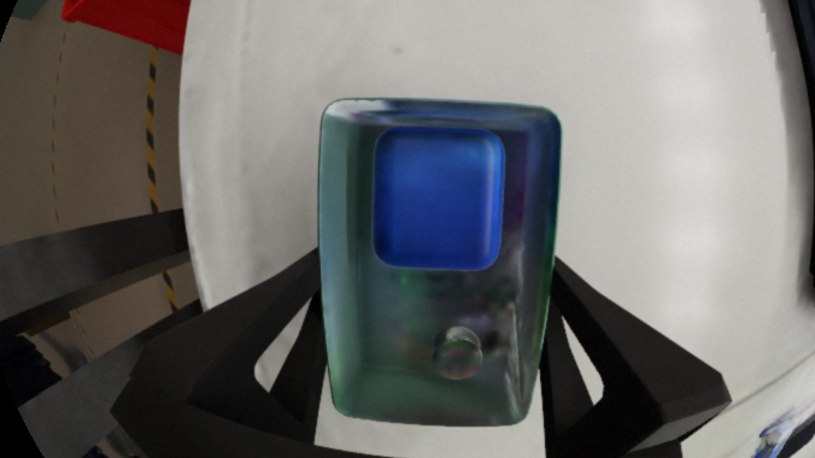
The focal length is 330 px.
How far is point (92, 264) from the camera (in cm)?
13.9
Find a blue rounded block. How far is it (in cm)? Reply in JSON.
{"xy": [452, 210], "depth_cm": 9.6}
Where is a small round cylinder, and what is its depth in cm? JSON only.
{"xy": [450, 353], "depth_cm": 11.6}
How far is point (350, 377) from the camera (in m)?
0.112
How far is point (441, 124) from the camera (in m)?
0.113
